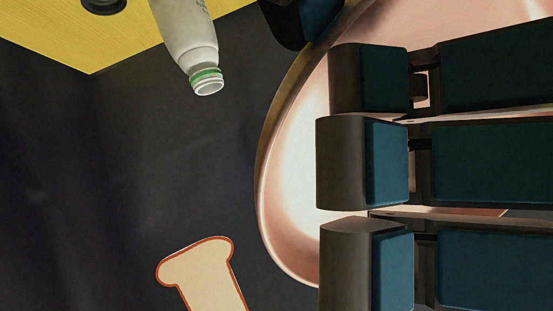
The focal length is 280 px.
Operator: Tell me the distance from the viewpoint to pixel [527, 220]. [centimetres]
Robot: 9.2 centimetres
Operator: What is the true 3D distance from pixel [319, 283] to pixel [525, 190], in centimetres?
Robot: 6.2 centimetres
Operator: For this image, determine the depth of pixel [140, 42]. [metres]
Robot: 0.531 metres
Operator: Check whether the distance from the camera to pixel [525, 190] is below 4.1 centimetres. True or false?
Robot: False
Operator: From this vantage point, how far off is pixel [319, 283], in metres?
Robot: 0.073 metres
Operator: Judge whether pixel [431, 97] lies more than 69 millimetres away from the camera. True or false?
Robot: True
